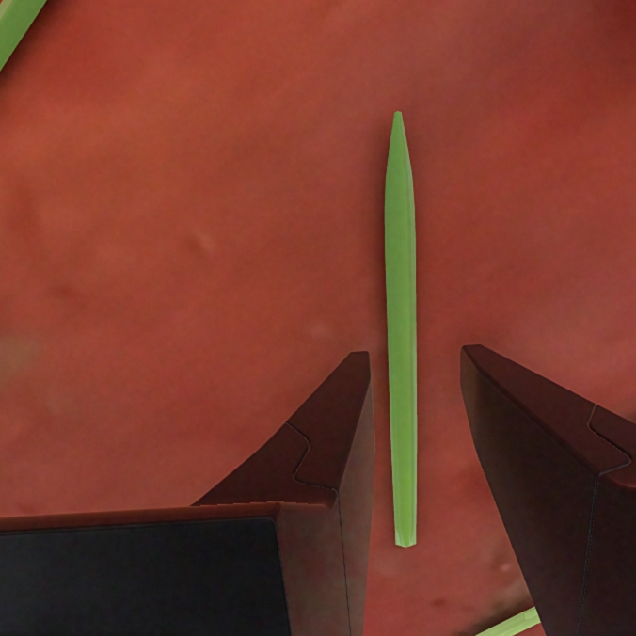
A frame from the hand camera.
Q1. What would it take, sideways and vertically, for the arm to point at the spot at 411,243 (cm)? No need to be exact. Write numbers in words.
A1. zero centimetres to the left / three centimetres up

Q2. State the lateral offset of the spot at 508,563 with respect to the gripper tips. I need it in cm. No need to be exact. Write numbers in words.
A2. three centimetres to the right

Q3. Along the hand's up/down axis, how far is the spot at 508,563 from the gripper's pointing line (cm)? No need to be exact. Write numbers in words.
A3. seven centimetres down

